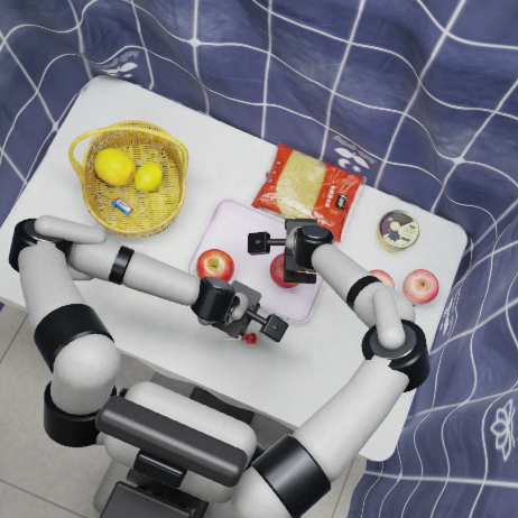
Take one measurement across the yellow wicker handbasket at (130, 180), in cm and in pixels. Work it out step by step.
Actual span ≈ 24.5 cm
Opposite edges: (82, 194), (188, 164)
Span in the image = √((188 - 82)² + (194 - 164)²) = 110 px
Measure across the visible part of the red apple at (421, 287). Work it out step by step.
Actual span ≈ 7.7 cm
Opposite edges: (408, 274), (432, 299)
Span in the image = √((432 - 408)² + (299 - 274)²) = 35 px
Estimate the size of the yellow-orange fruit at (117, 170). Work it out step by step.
Actual span ≈ 9.1 cm
Opposite edges: (99, 152), (129, 182)
Span in the image = √((129 - 99)² + (182 - 152)²) = 42 px
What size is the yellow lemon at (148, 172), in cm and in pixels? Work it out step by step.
Actual span ≈ 6.6 cm
Opposite edges: (148, 162), (148, 191)
Span in the image = 191 - 162 = 29 px
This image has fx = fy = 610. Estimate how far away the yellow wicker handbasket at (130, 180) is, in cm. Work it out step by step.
Distance from the camera = focal length · actual span / span in the image = 610 · 24.5 / 110 = 135.9 cm
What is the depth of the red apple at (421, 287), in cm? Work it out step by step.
Distance from the camera = focal length · actual span / span in the image = 610 · 7.7 / 35 = 134.2 cm
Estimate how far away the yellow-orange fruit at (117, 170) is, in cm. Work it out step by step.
Distance from the camera = focal length · actual span / span in the image = 610 · 9.1 / 42 = 132.2 cm
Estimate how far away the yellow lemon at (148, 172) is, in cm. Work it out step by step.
Distance from the camera = focal length · actual span / span in the image = 610 · 6.6 / 29 = 138.8 cm
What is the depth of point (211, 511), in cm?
176.4
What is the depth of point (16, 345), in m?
2.013
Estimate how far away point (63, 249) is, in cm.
93.1
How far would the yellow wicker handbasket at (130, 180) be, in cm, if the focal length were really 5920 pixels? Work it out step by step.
Distance from the camera = focal length · actual span / span in the image = 5920 · 24.5 / 110 = 1318.5 cm
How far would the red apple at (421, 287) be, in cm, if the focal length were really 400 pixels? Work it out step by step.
Distance from the camera = focal length · actual span / span in the image = 400 · 7.7 / 35 = 88.0 cm
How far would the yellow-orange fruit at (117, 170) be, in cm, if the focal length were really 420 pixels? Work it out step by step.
Distance from the camera = focal length · actual span / span in the image = 420 · 9.1 / 42 = 91.0 cm
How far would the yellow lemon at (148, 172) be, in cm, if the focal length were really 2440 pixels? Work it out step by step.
Distance from the camera = focal length · actual span / span in the image = 2440 · 6.6 / 29 = 555.3 cm
